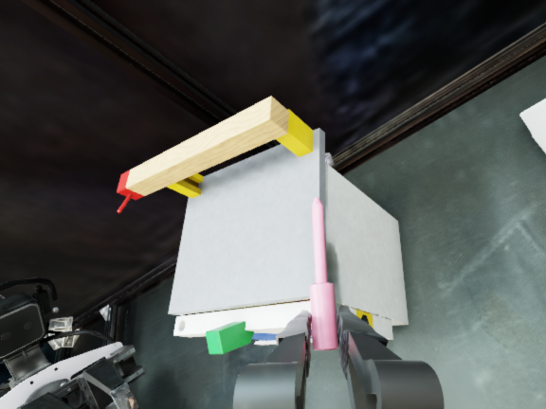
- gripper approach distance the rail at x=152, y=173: 12.6 cm
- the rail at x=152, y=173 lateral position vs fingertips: Left by 13.7 cm
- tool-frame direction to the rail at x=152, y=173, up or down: Up
